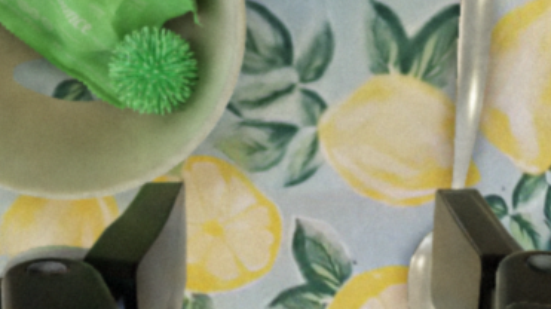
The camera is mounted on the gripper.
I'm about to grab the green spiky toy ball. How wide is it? 3.6 cm.
